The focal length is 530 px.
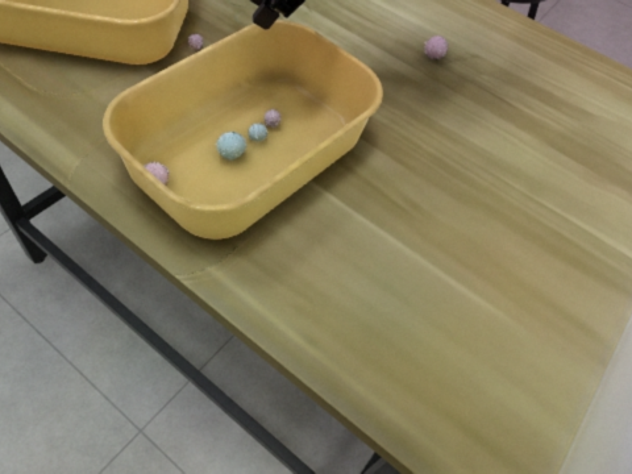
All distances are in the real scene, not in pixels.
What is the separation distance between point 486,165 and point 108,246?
100.3cm

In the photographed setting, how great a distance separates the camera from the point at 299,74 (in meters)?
0.593

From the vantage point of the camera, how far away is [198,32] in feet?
2.079

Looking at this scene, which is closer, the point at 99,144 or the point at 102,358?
the point at 99,144

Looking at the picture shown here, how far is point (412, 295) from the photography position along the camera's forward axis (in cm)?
47.1

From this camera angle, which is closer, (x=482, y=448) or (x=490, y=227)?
(x=482, y=448)

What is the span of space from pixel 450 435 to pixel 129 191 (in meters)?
0.347

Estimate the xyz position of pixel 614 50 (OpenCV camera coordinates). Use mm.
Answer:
(1114, -698, 2040)

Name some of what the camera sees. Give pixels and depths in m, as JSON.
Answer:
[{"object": "large light blue pom pom", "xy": [235, 145], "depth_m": 0.508}]

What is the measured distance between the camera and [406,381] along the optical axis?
16.79 inches

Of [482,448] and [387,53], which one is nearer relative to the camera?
[482,448]

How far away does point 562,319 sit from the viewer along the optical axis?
1.570 feet

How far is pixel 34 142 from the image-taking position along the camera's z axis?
50.9cm

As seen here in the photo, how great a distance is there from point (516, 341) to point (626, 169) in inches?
10.68

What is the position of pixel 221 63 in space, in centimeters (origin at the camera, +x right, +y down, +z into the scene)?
(-9.6, -17.7, 54.0)

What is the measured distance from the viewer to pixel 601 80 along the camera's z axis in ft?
2.233

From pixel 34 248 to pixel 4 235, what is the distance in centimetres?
14.5

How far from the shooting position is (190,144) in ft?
1.739
